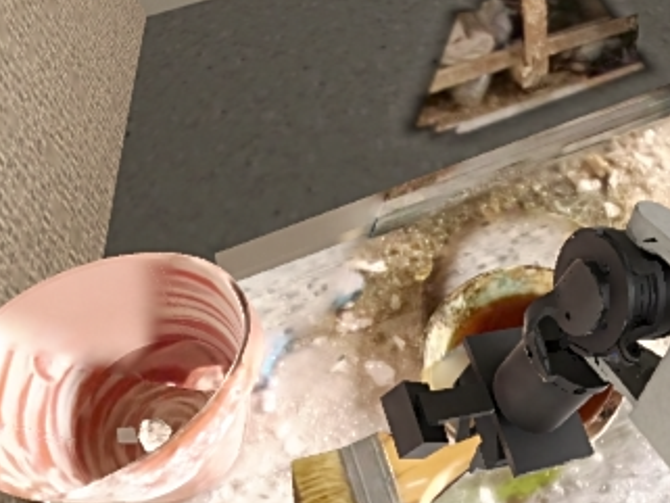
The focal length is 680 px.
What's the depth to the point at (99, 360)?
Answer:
approx. 672 mm
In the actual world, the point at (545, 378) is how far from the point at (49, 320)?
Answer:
approx. 444 mm
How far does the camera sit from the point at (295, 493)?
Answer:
approx. 522 mm
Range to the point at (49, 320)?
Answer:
approx. 592 mm
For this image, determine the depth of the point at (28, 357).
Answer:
approx. 592 mm
